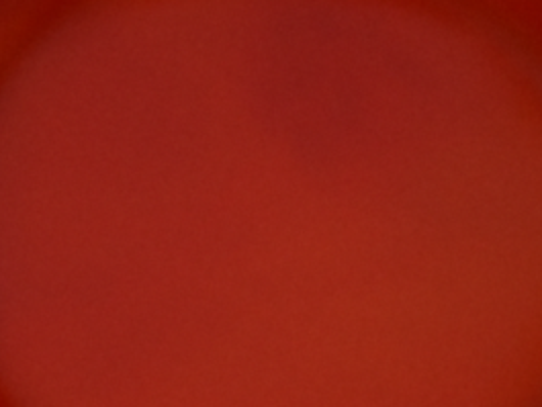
Question: Distance of the spot at 405,254 from the lens?
[A] 26.8 cm [B] 160.6 cm [C] 88.4 cm [D] 48.7 cm
Answer: [A]

Question: How far is the spot at 475,64 from where the picture was taken?
[A] 54.7 cm [B] 28.3 cm
Answer: [B]

Question: Could you estimate how far the spot at 479,371 is from the camera?
[A] 5.8 cm [B] 9.6 cm [C] 26.1 cm [D] 15.8 cm
Answer: [C]

Question: 20 cm — is the spot at 41,19 closer than that to the camera?
[A] Yes [B] No
Answer: [B]

Question: How much distance separates the camera from the spot at 428,136?
[A] 14.1 cm [B] 27.7 cm
Answer: [B]

Question: What is the depth value of the spot at 397,119?
[A] 27.8 cm [B] 18.4 cm
Answer: [A]

Question: Is the spot at 287,162 out past 60 cm from the camera?
[A] Yes [B] No
Answer: [B]

